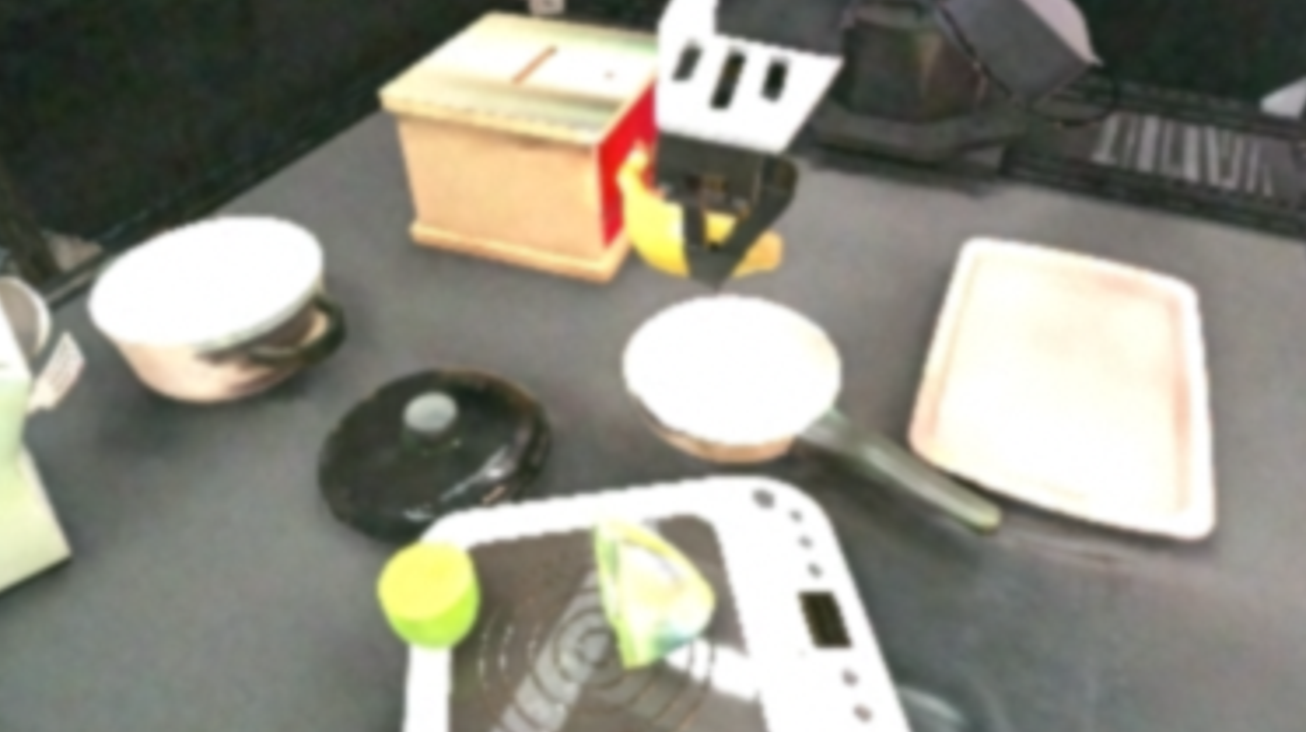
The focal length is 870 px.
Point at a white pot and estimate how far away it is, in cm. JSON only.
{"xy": [229, 306], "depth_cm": 53.7}
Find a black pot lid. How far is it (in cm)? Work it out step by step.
Pixel: (439, 443)
Edges: (322, 495), (542, 407)
Apparent size = √((542 - 322)² + (495 - 407)²) = 237 px
Actual size ≈ 11.4 cm
Distance from the camera = focal length · actual size / apparent size = 870 · 11.4 / 237 = 41.8 cm
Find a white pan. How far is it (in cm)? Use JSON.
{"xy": [702, 404], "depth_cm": 47.8}
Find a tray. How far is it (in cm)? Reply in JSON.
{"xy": [1097, 439], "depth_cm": 46.2}
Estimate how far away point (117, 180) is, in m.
0.580
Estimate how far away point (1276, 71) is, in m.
0.749
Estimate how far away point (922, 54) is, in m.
0.643
